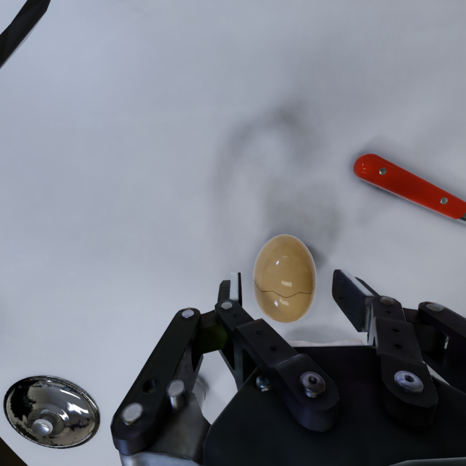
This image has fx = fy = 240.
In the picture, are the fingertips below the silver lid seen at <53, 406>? no
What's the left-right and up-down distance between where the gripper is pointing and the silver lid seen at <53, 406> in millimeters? 206 mm left / 143 mm down
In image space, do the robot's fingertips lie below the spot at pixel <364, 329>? no
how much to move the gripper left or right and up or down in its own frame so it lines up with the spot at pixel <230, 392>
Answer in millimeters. 38 mm left / 133 mm down
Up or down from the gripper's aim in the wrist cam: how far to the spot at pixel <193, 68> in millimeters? 138 mm up
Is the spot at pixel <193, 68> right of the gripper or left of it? left
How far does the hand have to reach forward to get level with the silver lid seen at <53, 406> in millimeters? 22 mm
